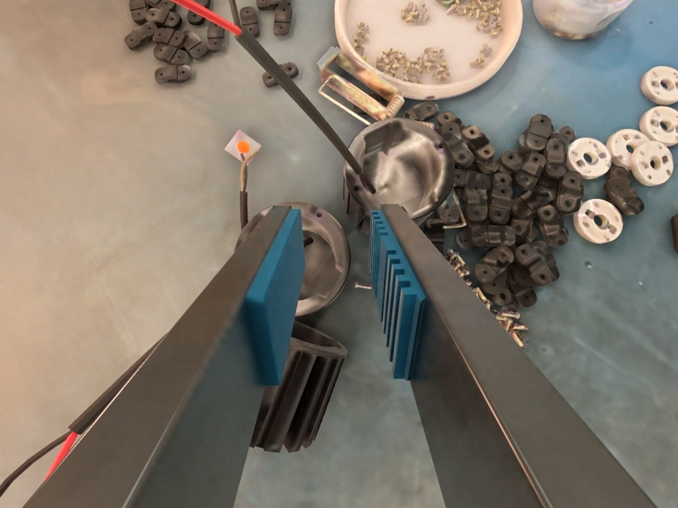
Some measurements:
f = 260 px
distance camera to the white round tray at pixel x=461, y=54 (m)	0.169
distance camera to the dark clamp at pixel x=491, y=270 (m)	0.139
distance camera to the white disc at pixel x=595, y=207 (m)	0.149
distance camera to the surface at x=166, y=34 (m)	0.170
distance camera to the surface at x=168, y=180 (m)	0.158
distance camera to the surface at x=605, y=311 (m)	0.143
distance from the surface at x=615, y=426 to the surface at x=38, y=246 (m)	0.331
